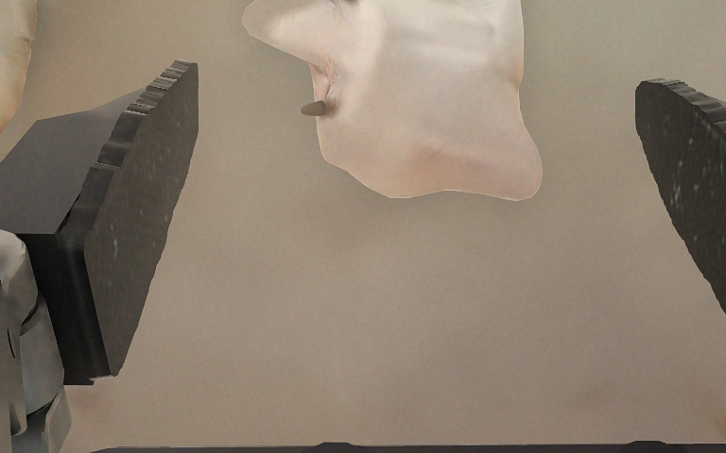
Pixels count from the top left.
The gripper's remaining advance to be level with the spot at (262, 6) is 1.2 inches.
Right now, the spot at (282, 42) is 1.3 inches from the gripper tips.
Measured left/right from the fingertips, the spot at (516, 8) sits 0.9 inches right.
Taken left-right from the claw, the spot at (262, 6) is located 1.2 inches left.
